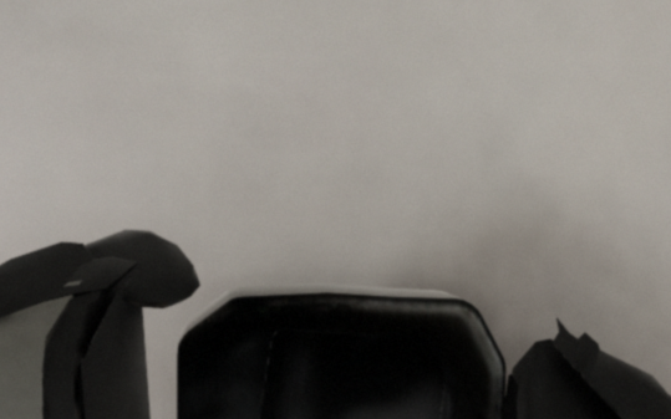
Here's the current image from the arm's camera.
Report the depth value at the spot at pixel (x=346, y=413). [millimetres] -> 111
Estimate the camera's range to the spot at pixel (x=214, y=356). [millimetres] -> 103
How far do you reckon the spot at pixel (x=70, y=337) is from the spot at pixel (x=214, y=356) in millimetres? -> 35
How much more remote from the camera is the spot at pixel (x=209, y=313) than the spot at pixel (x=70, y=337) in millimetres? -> 35
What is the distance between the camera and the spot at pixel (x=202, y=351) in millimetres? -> 103
